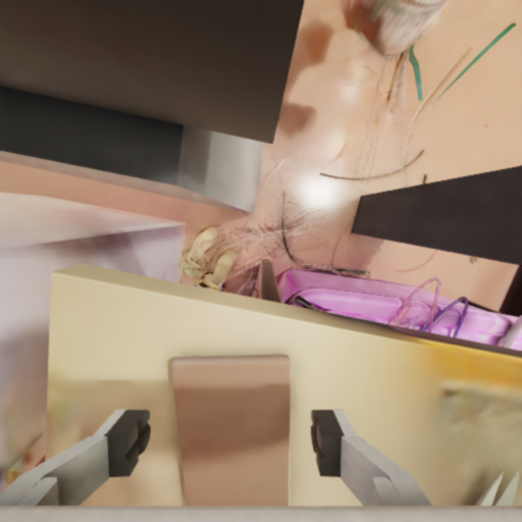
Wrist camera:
[request] up or down, tool frame, gripper line to point column 257, row 450, how far
(in millimetres)
[reply] 46 millimeters down
[request] Is point column 257, row 450 to the gripper's left or to its right?
[reply] Right
[request] Compute the left/right, up/down and forward/back components of the move to point column 269, row 345, in the hand frame. (in millimetres)
[reply] 20 millimeters to the right, then 24 millimeters up, then 31 millimeters forward
[request] is the gripper right of point column 101, row 502
[reply] Yes
[request] How far must the end effector move forward until its tips are level with the flat brown block? (in millimetres)
[reply] 27 millimeters
[request] Left/right offset of the flat brown block with respect to the end effector? (in millimetres)
[reply] 2 millimeters to the right
[request] Along the gripper's pointing direction, how far is the fingertip plane from point column 101, row 502? (in millimetres)
[reply] 46 millimeters
